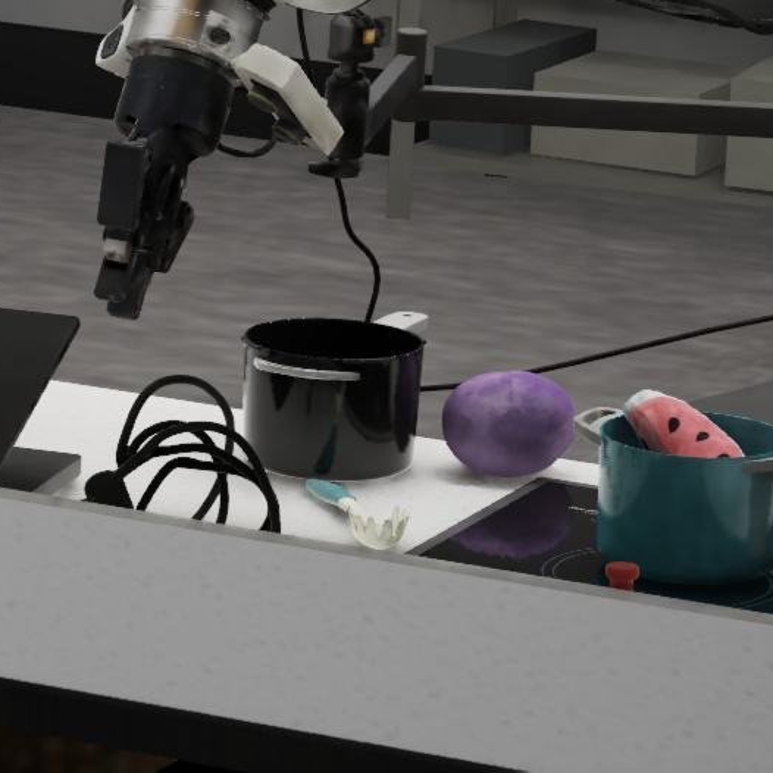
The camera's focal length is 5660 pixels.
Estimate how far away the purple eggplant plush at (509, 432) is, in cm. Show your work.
Actual span ≈ 6.6 cm
Opposite edges: (509, 372), (509, 477)
Apparent span = 477 - 372 = 105 px
Distance = focal length * actual span / apparent span = 5660 * 6.6 / 105 = 355.8 cm
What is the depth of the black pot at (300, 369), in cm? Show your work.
Actual span ≈ 10.9 cm
Opposite edges: (244, 398), (418, 396)
Apparent span = sqrt((418 - 244)^2 + (398 - 396)^2) = 174 px
Distance = focal length * actual span / apparent span = 5660 * 10.9 / 174 = 354.6 cm
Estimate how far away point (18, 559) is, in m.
3.076
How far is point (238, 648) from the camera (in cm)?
302.5
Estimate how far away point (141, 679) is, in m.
3.055
